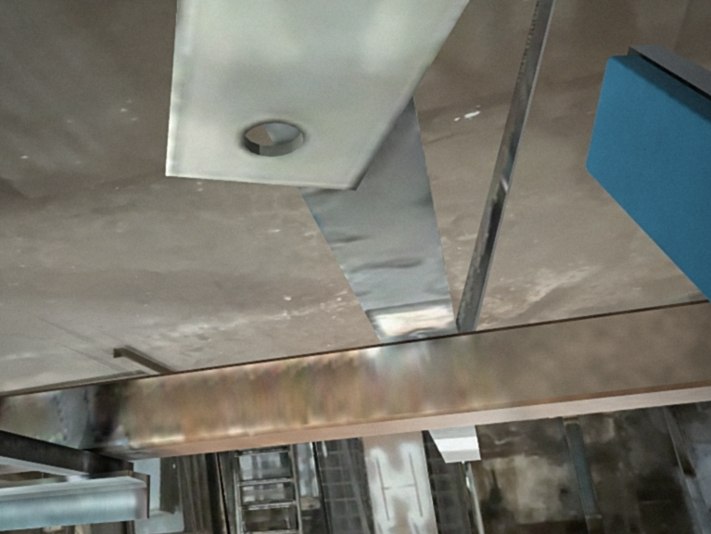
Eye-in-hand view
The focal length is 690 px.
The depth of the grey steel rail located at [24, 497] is 334 millimetres.
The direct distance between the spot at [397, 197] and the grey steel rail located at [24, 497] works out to 263 millimetres.
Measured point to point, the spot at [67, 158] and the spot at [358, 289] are 1518 millimetres apart.
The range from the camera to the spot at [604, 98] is 89 millimetres.
